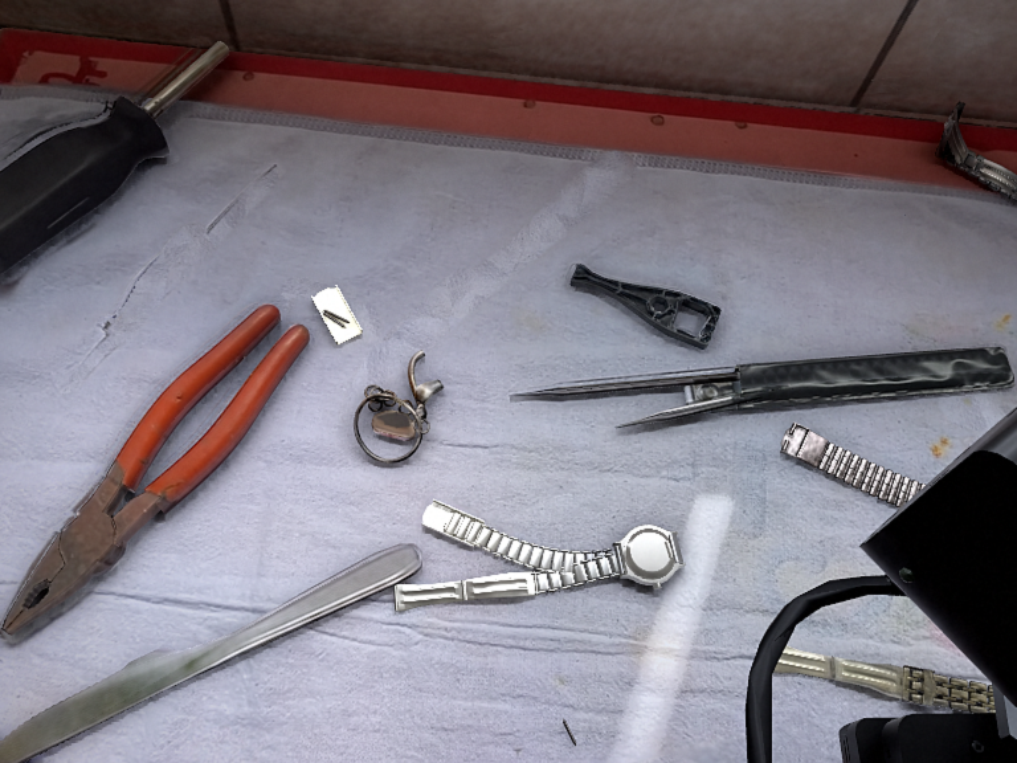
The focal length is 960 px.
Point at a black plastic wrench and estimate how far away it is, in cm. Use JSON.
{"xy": [662, 321], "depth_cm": 48.1}
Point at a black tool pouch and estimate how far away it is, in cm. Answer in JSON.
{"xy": [922, 372], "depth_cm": 47.1}
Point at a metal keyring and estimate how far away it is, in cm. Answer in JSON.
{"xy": [399, 420], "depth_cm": 45.2}
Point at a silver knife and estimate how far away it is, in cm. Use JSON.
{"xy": [315, 604], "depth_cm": 41.8}
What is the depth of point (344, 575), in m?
0.42
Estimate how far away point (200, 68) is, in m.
0.51
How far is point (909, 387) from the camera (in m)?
0.47
